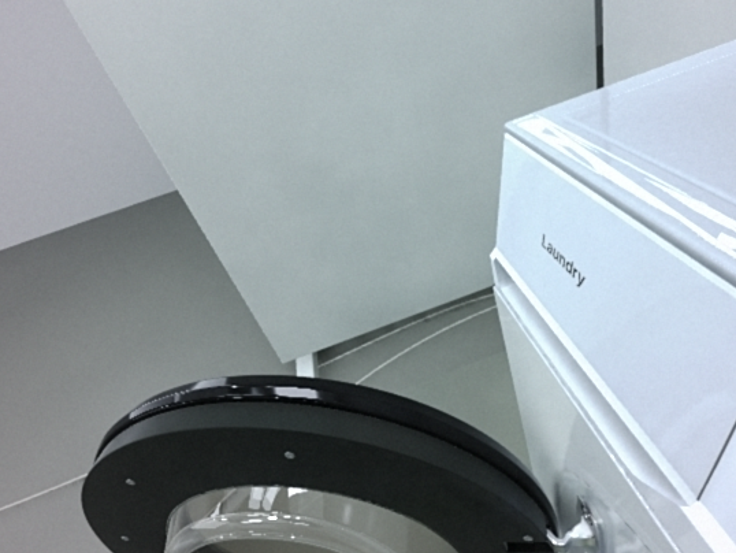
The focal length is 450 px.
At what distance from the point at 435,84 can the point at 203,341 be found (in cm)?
119.5

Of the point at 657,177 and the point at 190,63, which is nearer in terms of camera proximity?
the point at 657,177

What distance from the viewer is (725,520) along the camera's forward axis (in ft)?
0.538

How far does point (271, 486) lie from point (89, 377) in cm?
158.9

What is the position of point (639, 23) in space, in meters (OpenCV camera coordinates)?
(0.550, -0.512, 0.828)

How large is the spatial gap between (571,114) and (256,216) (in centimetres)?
91.8

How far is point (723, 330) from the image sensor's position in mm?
147

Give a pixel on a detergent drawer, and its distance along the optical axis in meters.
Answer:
(602,290), 0.211 meters

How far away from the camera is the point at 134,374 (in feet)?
5.373

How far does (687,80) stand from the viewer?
247 mm

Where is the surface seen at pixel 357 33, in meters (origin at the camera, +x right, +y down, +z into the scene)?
(-0.020, -0.504, 0.891)

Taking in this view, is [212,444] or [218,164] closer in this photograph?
[212,444]

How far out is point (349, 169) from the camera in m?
1.057

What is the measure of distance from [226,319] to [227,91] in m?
0.988

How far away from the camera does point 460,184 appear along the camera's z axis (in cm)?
112.7

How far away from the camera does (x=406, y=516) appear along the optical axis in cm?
40.2

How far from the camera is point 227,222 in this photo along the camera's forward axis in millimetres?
1087

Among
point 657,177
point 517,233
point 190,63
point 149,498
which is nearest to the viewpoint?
point 657,177
